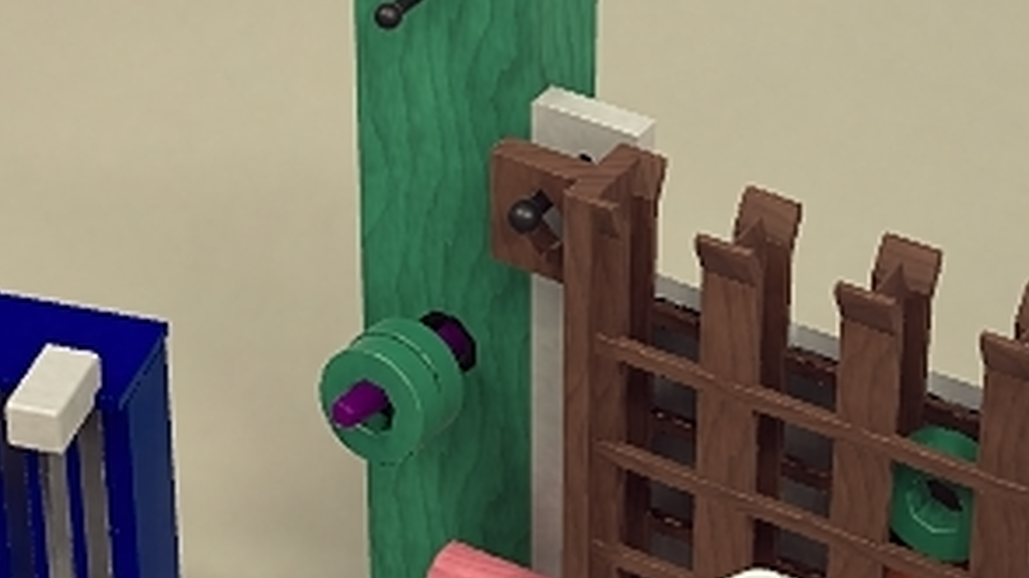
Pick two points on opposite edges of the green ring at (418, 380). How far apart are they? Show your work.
True size ≈ 3.0 cm
Edges: (336, 355), (424, 444)
Size in pixels = sqrt((424 - 336)^2 + (444 - 355)^2) = 125 px
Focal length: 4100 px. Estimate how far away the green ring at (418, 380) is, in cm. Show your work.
Depth = focal length * true size / size in pixels = 4100 * 3.0 / 125 = 98.4 cm
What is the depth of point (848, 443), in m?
0.910
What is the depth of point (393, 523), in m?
1.044
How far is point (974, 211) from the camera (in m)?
1.280
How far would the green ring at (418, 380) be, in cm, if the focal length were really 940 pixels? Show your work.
Depth = focal length * true size / size in pixels = 940 * 3.0 / 125 = 22.6 cm
